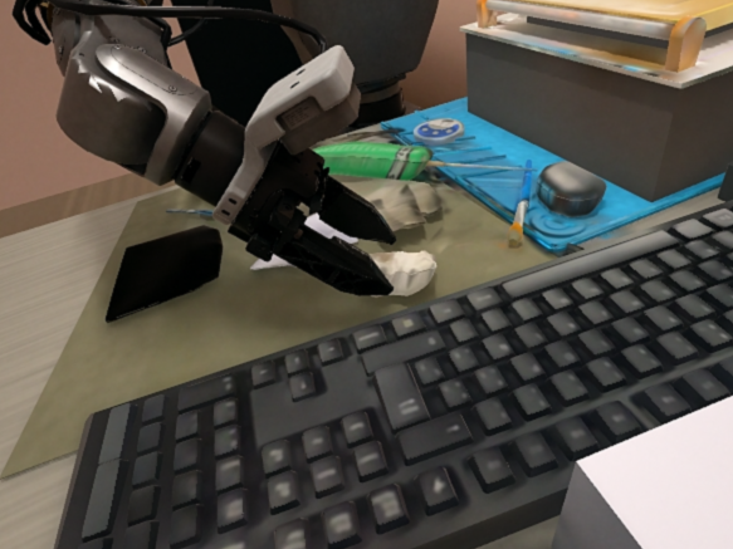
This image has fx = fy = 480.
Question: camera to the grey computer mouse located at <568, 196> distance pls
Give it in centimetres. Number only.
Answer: 35.5

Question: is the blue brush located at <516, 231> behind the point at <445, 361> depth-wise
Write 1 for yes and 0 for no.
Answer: 1

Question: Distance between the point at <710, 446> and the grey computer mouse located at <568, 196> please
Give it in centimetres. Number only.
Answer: 24.6

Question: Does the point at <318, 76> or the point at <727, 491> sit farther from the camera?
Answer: point at <318, 76>

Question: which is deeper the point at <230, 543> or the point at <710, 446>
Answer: point at <230, 543>

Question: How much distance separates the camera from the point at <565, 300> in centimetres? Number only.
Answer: 27.4

